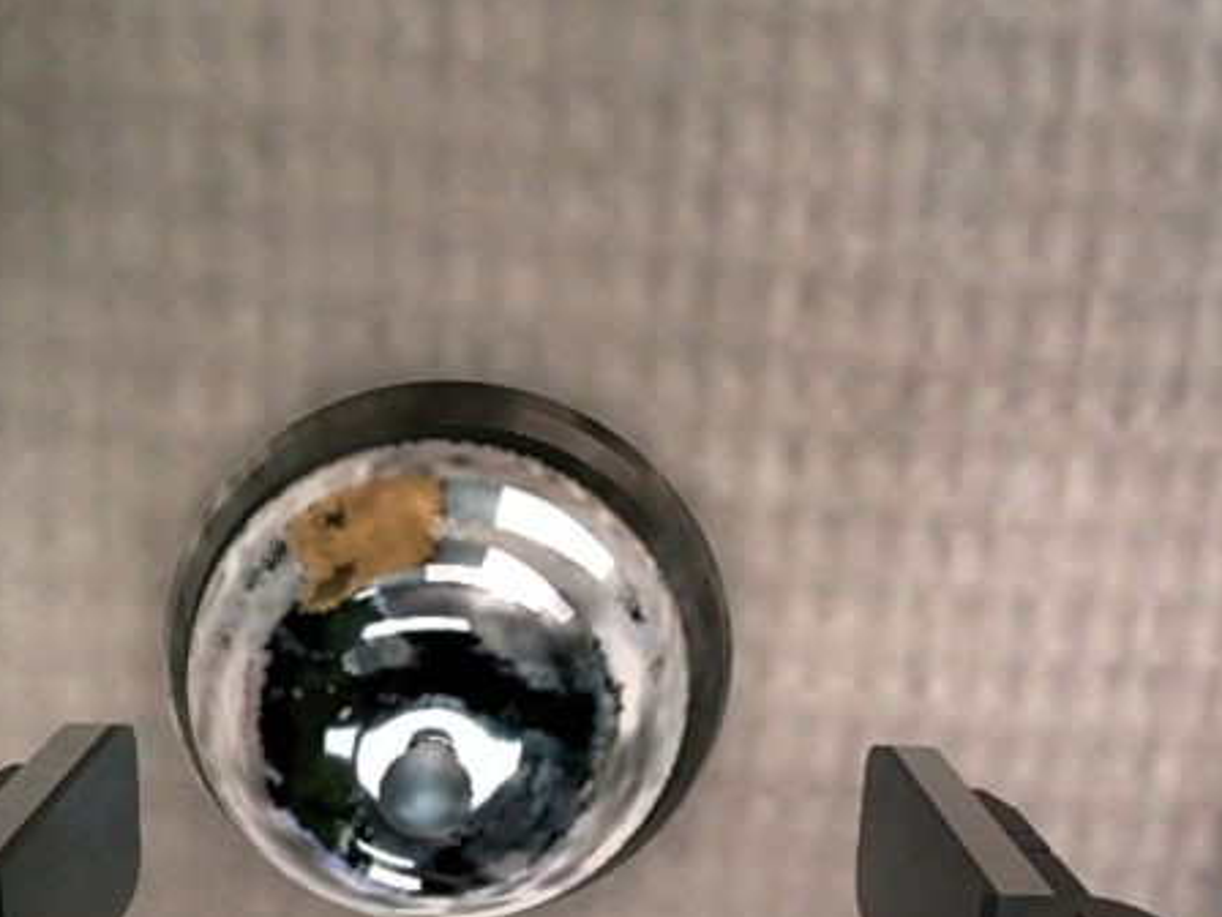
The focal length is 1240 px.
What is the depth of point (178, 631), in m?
0.175
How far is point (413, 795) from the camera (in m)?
0.137
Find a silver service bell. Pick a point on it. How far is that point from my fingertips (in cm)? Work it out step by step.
Where the fingertips would meet: at (502, 788), depth ≈ 15.3 cm
Silver service bell: at (503, 579), depth ≈ 14.9 cm
Forward = object depth − fingertip depth = 14.9 − 15.3 = -0.4 cm
Right of the fingertips ≈ 0.0 cm
Down from the fingertips ≈ -2.6 cm
Straight-line distance = √(forward² + right² + down²) = √((-0.4)² + 0.0² + (-2.6)²) = 2.6 cm
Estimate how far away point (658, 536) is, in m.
0.173
